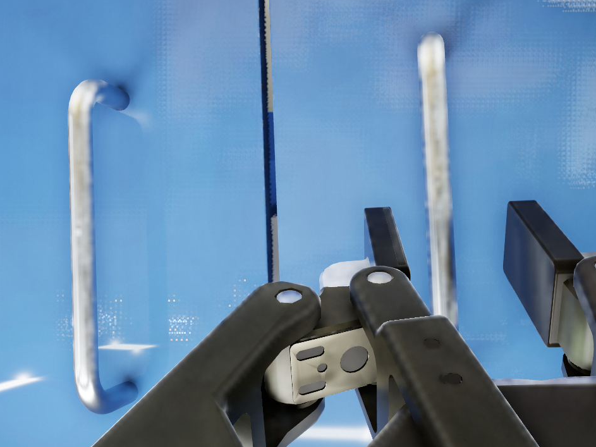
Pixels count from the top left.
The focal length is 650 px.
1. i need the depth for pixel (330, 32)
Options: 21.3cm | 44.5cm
21.3cm
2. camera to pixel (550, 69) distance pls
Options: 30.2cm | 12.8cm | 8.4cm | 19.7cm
19.7cm
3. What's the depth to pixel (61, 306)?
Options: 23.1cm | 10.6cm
23.1cm
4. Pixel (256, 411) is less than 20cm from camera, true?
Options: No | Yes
Yes
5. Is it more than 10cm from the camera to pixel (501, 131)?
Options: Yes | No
Yes
